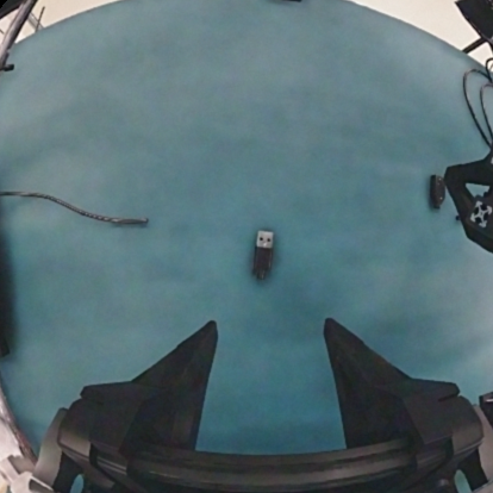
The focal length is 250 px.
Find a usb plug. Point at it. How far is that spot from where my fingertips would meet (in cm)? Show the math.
Where the fingertips would meet: at (270, 335), depth ≈ 13.4 cm
Usb plug: at (267, 255), depth ≈ 19.4 cm
Ahead = object depth − fingertip depth = 19.4 − 13.4 = 6.0 cm
Right of the fingertips ≈ -0.1 cm
Down from the fingertips ≈ -4.5 cm
Total distance = √(ahead² + right² + down²) = √(6.0² + (-0.1)² + (-4.5)²) = 7.5 cm
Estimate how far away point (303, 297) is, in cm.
20.9
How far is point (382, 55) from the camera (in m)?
0.20
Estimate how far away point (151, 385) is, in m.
0.08
